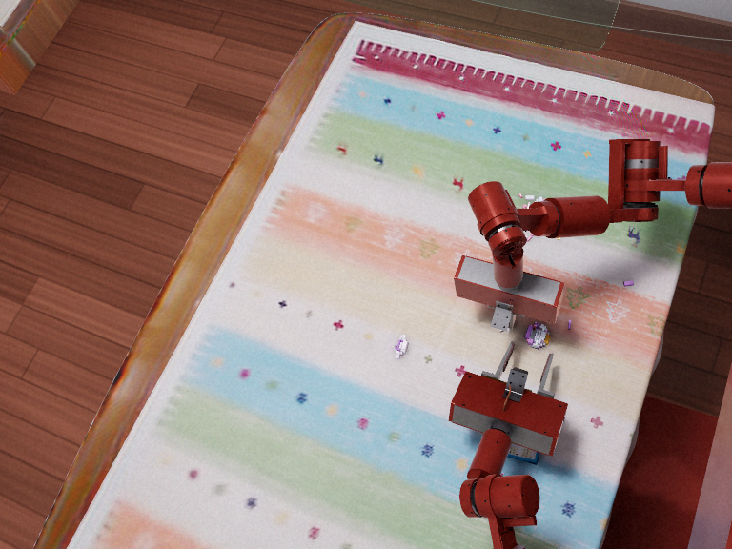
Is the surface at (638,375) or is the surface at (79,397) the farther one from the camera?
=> the surface at (79,397)
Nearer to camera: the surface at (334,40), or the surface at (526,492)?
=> the surface at (526,492)
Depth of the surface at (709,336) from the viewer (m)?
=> roughly 2.10 m
